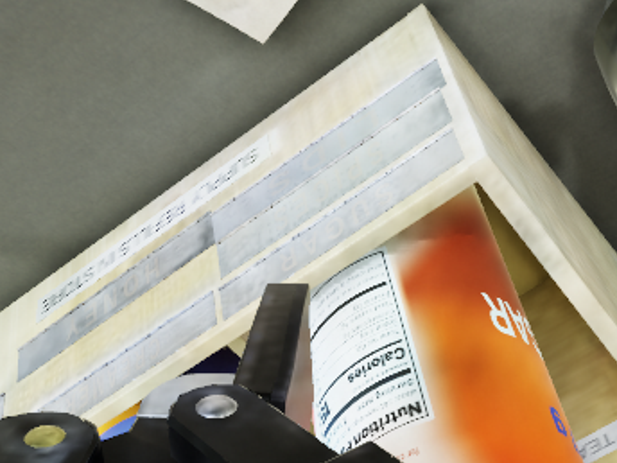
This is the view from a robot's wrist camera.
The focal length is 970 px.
Which object lies further away from the lens, pixel x=305, y=384 or pixel x=17, y=230?
Options: pixel x=305, y=384 | pixel x=17, y=230
-> pixel x=17, y=230
Depth to pixel x=454, y=151, please.
Options: 282 millimeters | 546 millimeters
-> 282 millimeters
Pixel x=17, y=230 and pixel x=454, y=151: distance?
Options: 113 millimeters | 463 millimeters | 290 millimeters | 181 millimeters
-> 181 millimeters
Which of the two, pixel x=243, y=392 or pixel x=463, y=126, is further from the camera?
Options: pixel x=463, y=126 | pixel x=243, y=392
-> pixel x=463, y=126
How far back from the lens is pixel x=323, y=433?
Options: 283 millimeters | 451 millimeters | 111 millimeters | 177 millimeters
-> 283 millimeters
What's the range from the camera to pixel x=458, y=365?
Options: 265 millimeters | 167 millimeters
-> 265 millimeters
